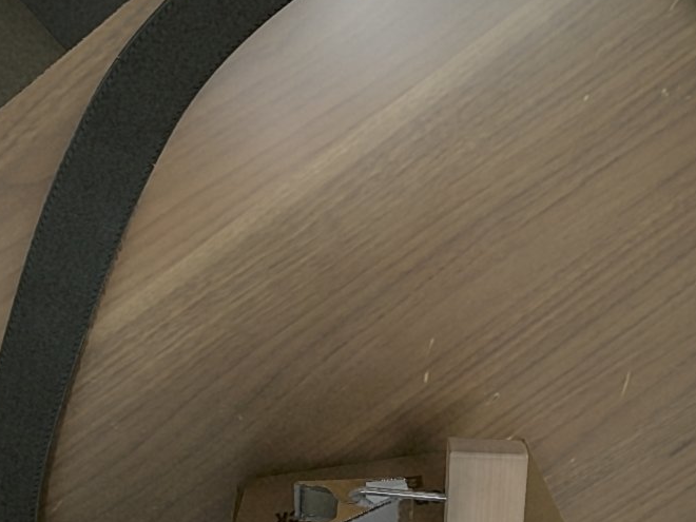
Operator: Give me the depth of the belt at column 55, row 282. Round it.
Robot: 26cm
Operator: Distance of the wooden hanger at column 363, row 515 from camera < 10cm? Return a boolean.
Robot: False
Operator: depth from camera for point column 691, row 316
Round it.
Robot: 27cm
Operator: Depth of point column 78, row 78 from the viewer? Round it.
Robot: 24cm
Operator: Kindly provide the distance between the belt at column 55, row 282 and the wooden hanger at column 363, row 515. Round it.
Robot: 17cm
